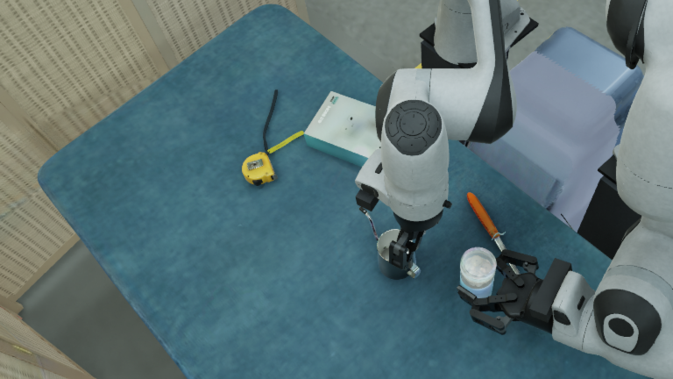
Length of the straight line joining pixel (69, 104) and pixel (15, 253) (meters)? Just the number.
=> 0.54
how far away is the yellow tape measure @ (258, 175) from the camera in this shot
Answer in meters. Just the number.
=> 1.32
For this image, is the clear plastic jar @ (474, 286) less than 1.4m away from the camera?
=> yep
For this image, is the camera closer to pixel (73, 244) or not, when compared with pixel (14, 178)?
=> nope
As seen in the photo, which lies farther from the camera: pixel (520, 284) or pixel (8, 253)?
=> pixel (8, 253)
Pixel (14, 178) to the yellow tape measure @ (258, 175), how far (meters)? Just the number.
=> 0.96
